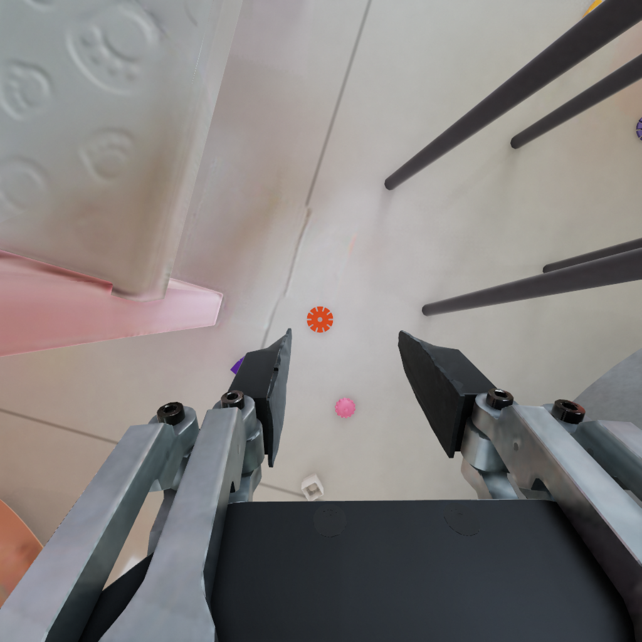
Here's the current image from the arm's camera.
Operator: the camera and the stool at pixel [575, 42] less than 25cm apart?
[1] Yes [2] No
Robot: 1
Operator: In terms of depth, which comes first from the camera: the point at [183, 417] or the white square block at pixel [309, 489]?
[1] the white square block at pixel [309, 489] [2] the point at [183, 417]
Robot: 2
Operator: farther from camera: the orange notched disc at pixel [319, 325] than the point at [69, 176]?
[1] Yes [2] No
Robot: 1
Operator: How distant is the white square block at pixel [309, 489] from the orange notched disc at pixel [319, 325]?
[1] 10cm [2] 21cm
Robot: 2
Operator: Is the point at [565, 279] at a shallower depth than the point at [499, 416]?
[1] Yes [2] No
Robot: 2
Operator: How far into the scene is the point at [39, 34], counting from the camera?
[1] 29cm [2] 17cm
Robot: 2
